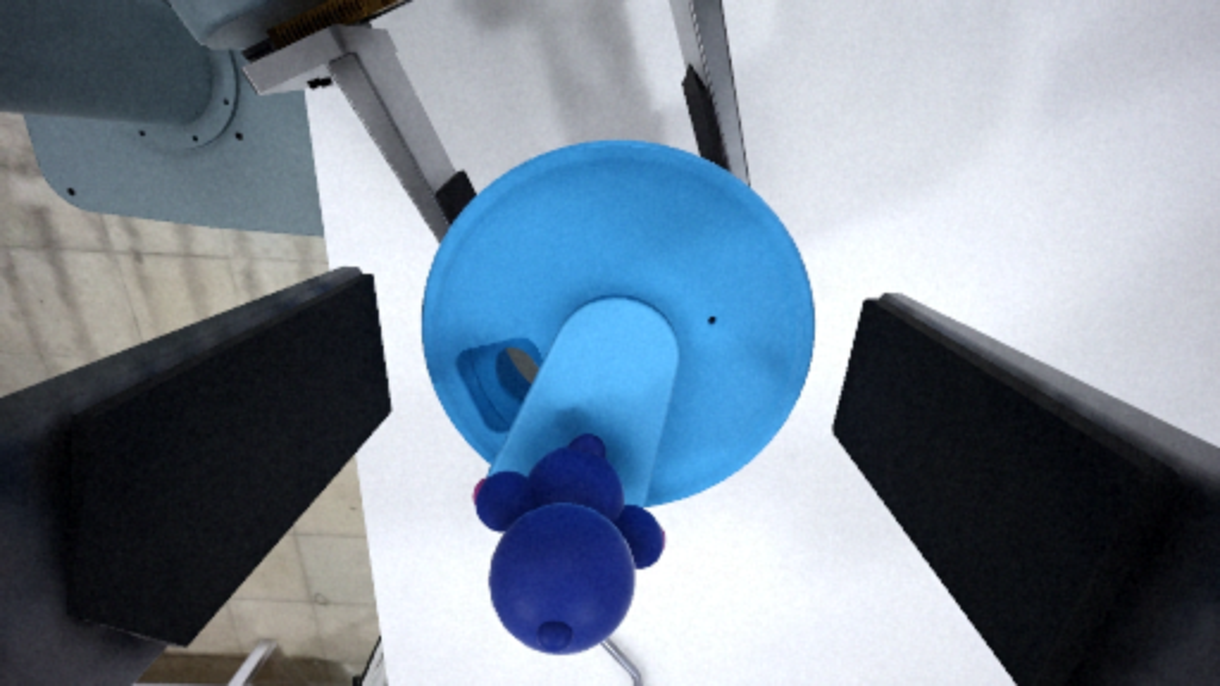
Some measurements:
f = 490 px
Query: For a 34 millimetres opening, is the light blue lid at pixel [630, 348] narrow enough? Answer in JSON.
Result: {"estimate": false}
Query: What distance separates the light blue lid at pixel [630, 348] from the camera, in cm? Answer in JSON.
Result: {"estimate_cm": 9.5}
